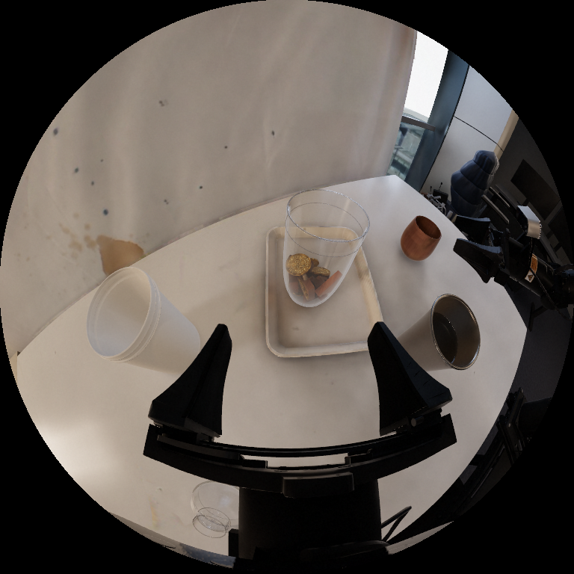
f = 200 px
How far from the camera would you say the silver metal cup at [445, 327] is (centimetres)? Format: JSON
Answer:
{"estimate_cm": 19.6}
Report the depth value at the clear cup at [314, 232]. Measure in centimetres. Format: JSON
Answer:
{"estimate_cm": 26.2}
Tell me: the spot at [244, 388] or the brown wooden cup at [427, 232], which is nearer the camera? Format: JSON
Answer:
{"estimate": "spot at [244, 388]"}
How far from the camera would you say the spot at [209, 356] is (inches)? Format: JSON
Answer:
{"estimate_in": 3.9}
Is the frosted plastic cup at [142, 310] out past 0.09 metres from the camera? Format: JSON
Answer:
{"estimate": true}
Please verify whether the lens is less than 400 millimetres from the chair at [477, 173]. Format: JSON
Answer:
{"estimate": false}
